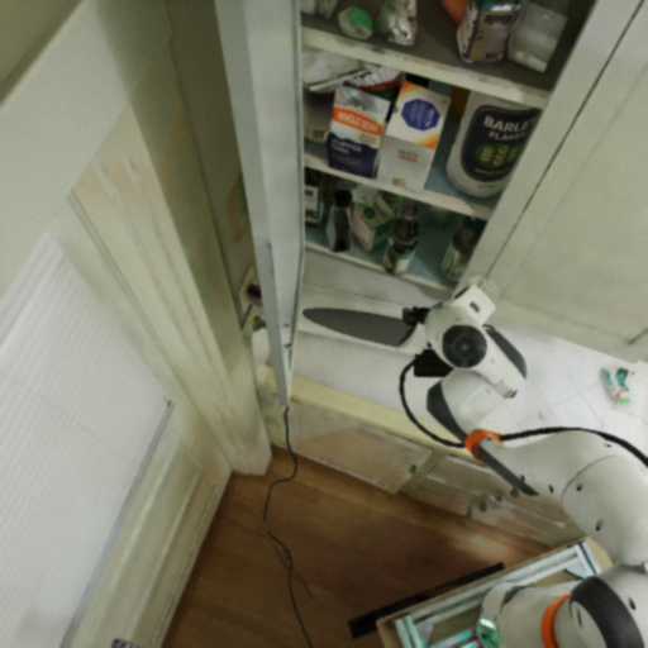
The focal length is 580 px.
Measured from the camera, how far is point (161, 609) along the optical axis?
80.55 inches

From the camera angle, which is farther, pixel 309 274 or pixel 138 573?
pixel 138 573

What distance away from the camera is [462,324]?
3.017 ft

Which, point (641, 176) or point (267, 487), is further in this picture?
point (267, 487)

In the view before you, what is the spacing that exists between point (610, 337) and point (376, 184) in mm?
632

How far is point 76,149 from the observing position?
1.694ft

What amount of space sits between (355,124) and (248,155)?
551mm

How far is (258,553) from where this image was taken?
2325mm

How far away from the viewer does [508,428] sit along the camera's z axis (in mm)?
1631

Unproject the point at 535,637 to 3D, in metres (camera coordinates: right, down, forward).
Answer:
(0.348, 0.514, 0.960)

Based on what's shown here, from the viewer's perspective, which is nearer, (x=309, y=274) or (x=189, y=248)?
(x=189, y=248)

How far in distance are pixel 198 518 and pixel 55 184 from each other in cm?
187.4

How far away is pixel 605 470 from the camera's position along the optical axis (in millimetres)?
749

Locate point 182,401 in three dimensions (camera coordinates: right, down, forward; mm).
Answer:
(-364, 201, 1507)

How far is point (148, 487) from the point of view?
149.2 centimetres

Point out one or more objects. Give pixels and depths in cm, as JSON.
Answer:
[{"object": "white box", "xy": [418, 123], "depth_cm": 105.2}, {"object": "crumpled wrapper", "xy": [620, 386], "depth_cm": 167.9}, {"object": "dark glass bottle", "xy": [403, 225], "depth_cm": 123.7}]

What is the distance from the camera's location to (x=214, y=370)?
1295 mm

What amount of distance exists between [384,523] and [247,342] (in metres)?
1.354
